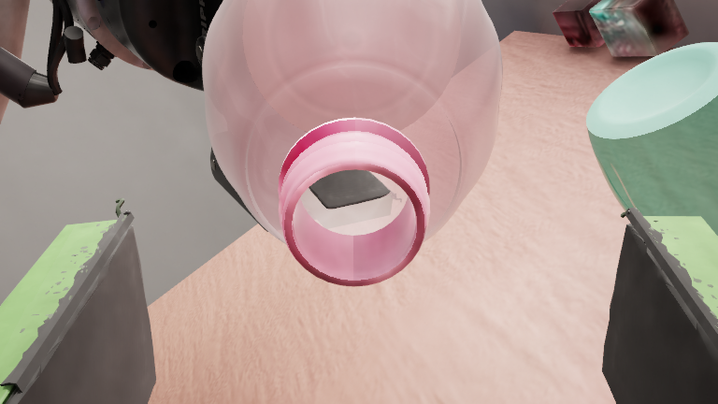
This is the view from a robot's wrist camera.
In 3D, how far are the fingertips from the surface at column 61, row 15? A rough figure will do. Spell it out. Thirty centimetres
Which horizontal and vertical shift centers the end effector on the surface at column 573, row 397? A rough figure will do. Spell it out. Right twelve centimetres, down twenty-three centimetres
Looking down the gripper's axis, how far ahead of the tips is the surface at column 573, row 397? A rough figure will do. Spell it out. Twenty-five centimetres
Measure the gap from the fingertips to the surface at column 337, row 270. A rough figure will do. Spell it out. Four centimetres
